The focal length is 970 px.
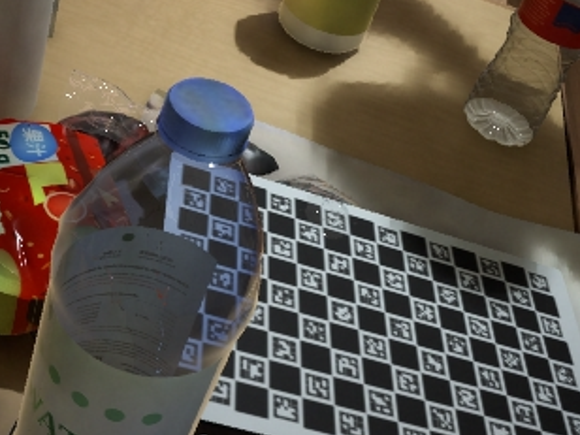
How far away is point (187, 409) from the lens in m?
0.384

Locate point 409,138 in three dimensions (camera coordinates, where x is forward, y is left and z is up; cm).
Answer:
(82.2, -10.1, 6.7)

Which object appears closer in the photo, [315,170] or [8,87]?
[8,87]

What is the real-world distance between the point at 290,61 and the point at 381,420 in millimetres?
395

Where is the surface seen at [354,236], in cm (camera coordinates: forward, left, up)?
(65.2, -4.3, -1.3)

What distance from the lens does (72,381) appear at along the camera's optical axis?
36.9 cm

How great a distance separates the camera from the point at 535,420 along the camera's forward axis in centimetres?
60.3

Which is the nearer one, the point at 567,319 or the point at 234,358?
the point at 234,358

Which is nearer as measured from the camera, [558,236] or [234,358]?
[234,358]

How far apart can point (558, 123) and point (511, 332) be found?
0.327 metres

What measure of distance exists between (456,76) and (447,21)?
10.0 centimetres

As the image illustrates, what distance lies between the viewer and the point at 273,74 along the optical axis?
0.829 meters

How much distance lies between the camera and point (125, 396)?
364mm

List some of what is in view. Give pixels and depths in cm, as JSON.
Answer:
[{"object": "clear tall bottle", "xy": [121, 247], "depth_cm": 32.7}, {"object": "wipes canister", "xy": [341, 10], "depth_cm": 84.4}]

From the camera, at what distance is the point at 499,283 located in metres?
0.681

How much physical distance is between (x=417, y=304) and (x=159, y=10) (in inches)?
14.87

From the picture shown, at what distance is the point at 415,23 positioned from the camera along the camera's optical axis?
0.971 m

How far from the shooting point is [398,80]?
2.900ft
